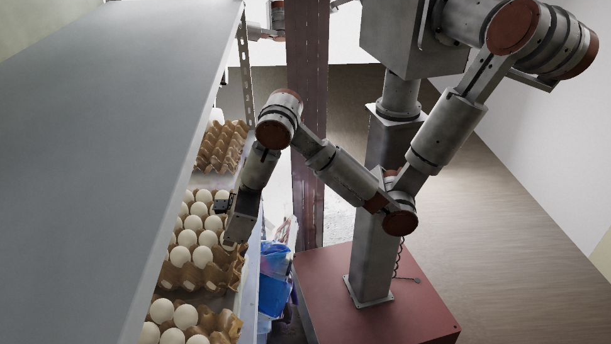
[request] Is pixel (9, 249) less than 0.1 meters out from the lens?
[reply] no
[request] which is nearer, the empty egg tray at (214, 143) or pixel (270, 137)
[reply] The closer one is pixel (270, 137).
[request] Judging from the image, how far is pixel (452, 68) from the empty egg tray at (214, 143)?
[reply] roughly 0.798 meters
[request] Pixel (452, 68) or pixel (345, 338): which one is farther away from the camera?
[reply] My answer is pixel (345, 338).
